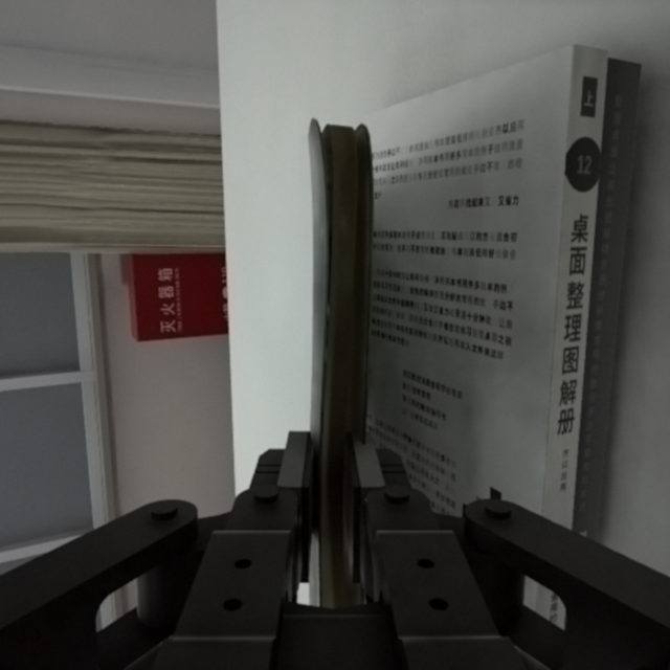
What distance along the pointing axis separates the jaws from the spot at pixel (x=638, y=73)? Measure in mm.
Answer:
47
pointing at the spot at pixel (x=456, y=136): required horizontal and vertical move
Measure in mm. Positive means right and up.
Answer:
45, 95
What's the sideways correction so the jaws line up with the spot at pixel (x=593, y=203)? Measure in mm. Count right as positive.
Answer:
77
In this wrist-cam shot, is the spot at pixel (x=638, y=73) on the left or the right side of the fingers?
Answer:
right
Vertical misalignment, gripper frame, to the spot at pixel (x=638, y=73): how much and which way? Measure in mm. Use signs: + is up.
Answer:
110
distance from camera to the spot at pixel (x=593, y=203)? Measure in mm.
Answer:
169
